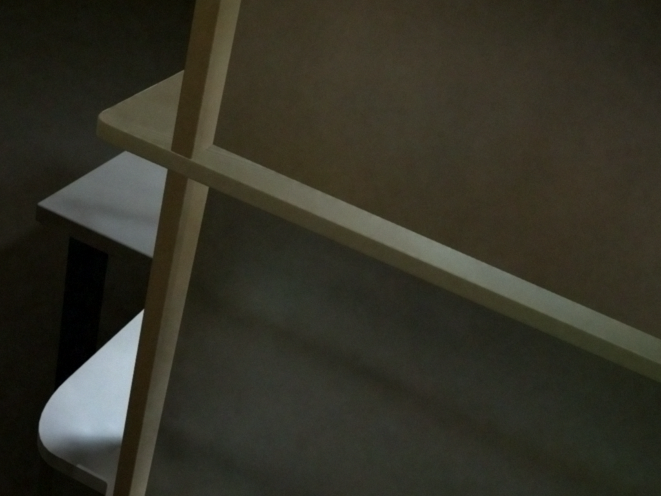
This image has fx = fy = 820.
Can you tell how much farther the camera is from pixel (x=156, y=323) than from pixel (x=461, y=219)? -> 6.3 cm
what depth is pixel (x=162, y=329) at -> 40.5 cm
Estimate how far from the lens pixel (x=217, y=105) is. -> 35.3 cm
